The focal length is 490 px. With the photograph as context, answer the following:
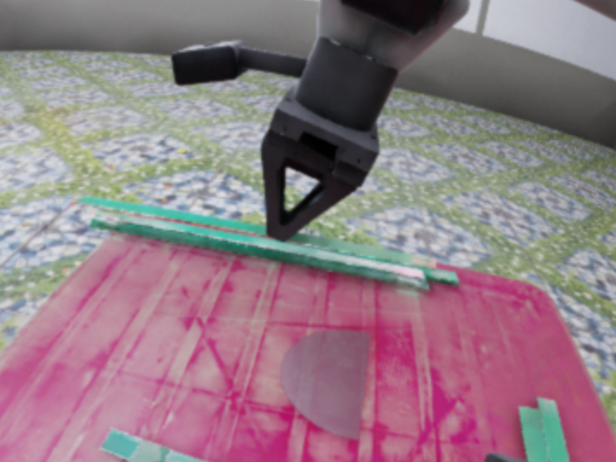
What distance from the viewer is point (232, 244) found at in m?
0.423

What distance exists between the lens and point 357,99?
291 mm

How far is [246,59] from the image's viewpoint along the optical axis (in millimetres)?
305

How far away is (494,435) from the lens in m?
0.274

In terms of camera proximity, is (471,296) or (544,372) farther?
(471,296)

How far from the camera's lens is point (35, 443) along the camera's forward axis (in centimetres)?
21.3

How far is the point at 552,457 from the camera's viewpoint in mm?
255

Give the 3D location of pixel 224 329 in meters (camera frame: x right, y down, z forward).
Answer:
(-0.057, 0.066, 0.326)

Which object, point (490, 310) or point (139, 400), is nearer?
point (139, 400)

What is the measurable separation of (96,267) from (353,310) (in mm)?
205

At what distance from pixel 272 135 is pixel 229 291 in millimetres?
128

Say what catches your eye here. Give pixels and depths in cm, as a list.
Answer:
- dark semicircle (312,374): 29.8 cm
- long green strip (170,213): 37.2 cm

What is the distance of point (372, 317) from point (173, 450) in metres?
0.187

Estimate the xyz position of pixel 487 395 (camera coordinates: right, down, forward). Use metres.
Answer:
(0.123, 0.108, 0.306)

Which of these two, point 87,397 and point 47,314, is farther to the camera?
point 47,314

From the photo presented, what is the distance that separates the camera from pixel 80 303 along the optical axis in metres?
0.323

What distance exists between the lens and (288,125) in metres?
0.278
